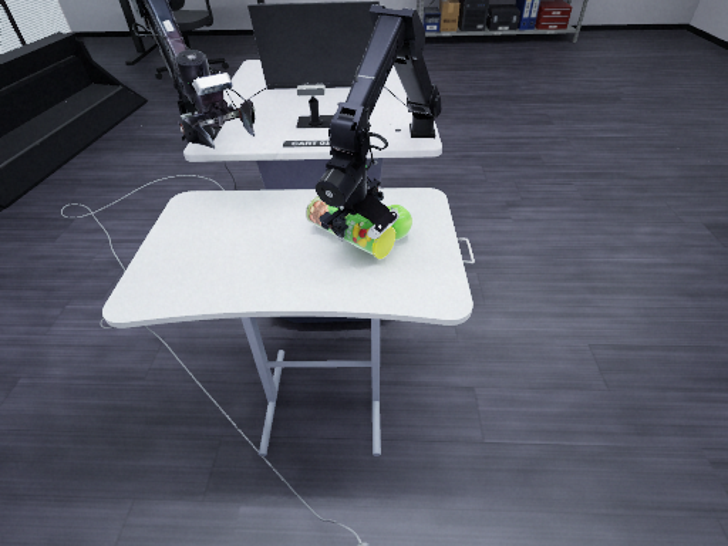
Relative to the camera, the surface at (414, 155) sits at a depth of 1.14 m.
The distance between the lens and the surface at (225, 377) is 1.49 m.
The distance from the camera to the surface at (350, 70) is 1.39 m.
